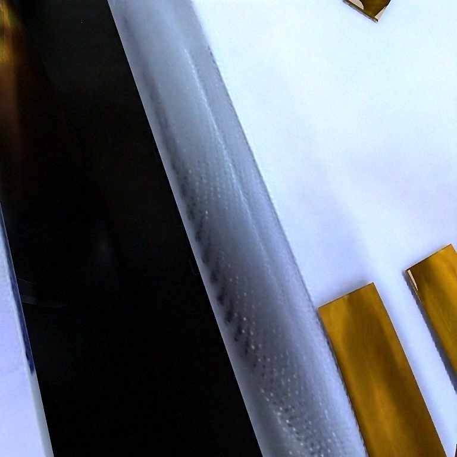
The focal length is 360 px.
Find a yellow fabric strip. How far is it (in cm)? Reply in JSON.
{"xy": [393, 383], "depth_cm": 16.5}
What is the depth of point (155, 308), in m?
0.885
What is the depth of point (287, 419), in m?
0.165
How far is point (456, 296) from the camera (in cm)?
18.3
